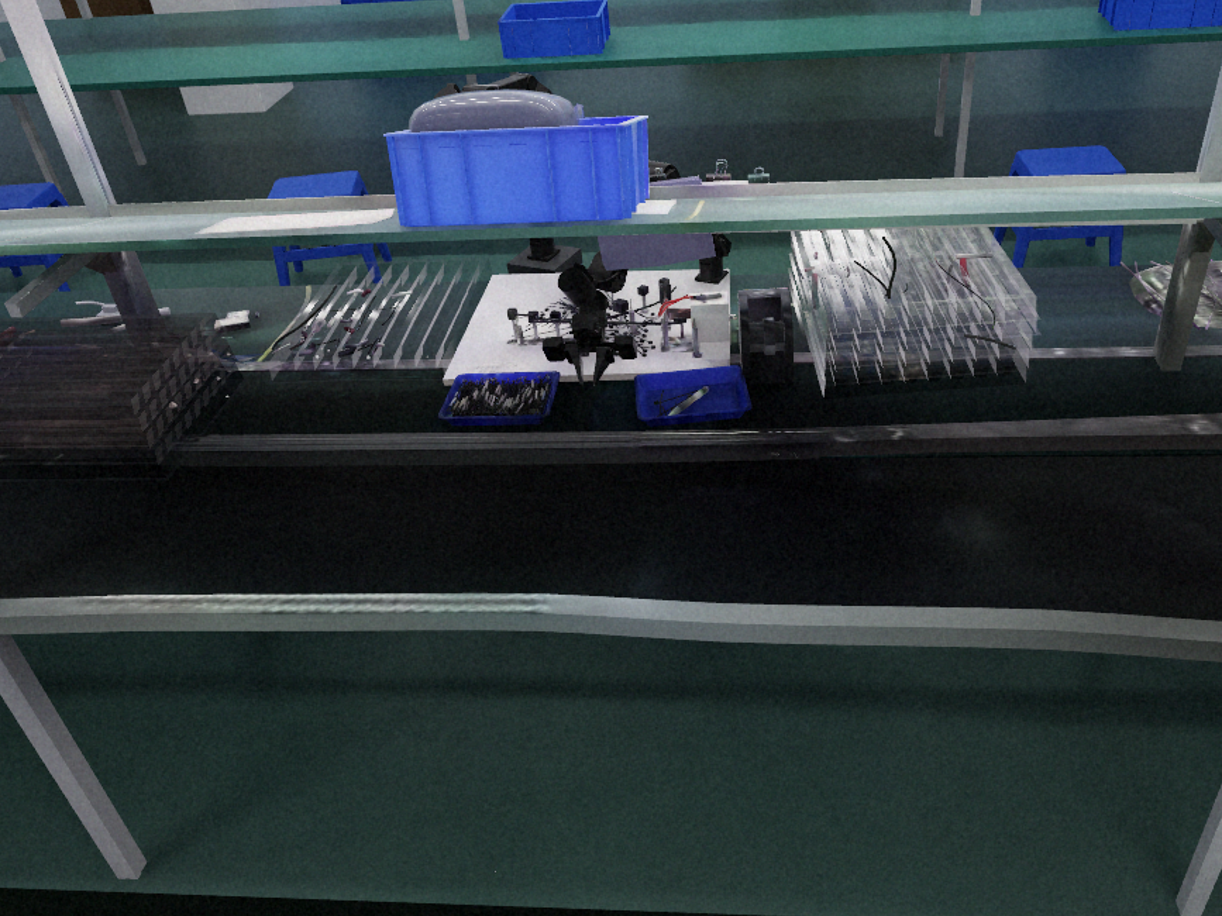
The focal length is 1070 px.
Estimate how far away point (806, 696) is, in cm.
254.8
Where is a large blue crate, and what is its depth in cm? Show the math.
Pixel: (488, 169)
Edge pixels: (393, 179), (648, 166)
Span in pixels = √((648 - 393)² + (179 - 166)²) = 255 px
Physical span ≈ 45.7 cm
Depth = focal length · physical span / span in pixels = 1070 · 45.7 / 255 = 191.8 cm
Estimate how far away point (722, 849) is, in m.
2.231
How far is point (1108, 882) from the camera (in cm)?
211.4
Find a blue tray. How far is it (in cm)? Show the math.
Pixel: (727, 392)
Edge pixels: (636, 401), (748, 390)
Span in pixels = √((748 - 636)² + (401 - 390)²) = 113 px
Physical span ≈ 22.5 cm
Depth = focal length · physical span / span in pixels = 1070 · 22.5 / 113 = 213.1 cm
